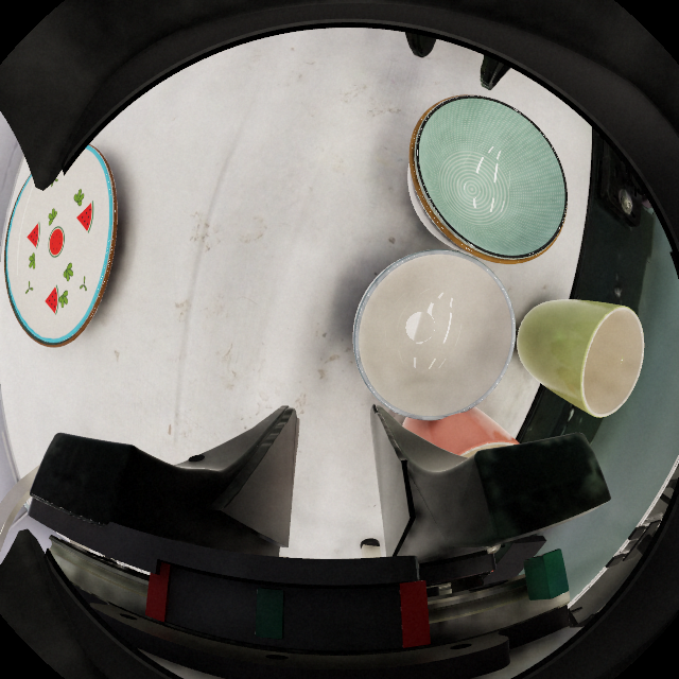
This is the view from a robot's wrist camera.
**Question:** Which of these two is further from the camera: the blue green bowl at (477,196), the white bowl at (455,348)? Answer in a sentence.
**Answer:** When the blue green bowl at (477,196) and the white bowl at (455,348) are compared by camera distance, the farther is the white bowl.

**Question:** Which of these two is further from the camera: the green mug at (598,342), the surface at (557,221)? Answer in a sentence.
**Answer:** When the green mug at (598,342) and the surface at (557,221) are compared by camera distance, the farther is the green mug at (598,342).

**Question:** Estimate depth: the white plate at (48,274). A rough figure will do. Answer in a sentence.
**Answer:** In this image, the depth of the white plate at (48,274) is roughly 21 cm.

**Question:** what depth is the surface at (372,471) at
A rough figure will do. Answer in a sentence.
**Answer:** Relative to the camera, the surface at (372,471) sits at a depth of 27 cm.

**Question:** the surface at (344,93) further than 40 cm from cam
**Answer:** No.

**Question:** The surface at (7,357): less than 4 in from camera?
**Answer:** No.

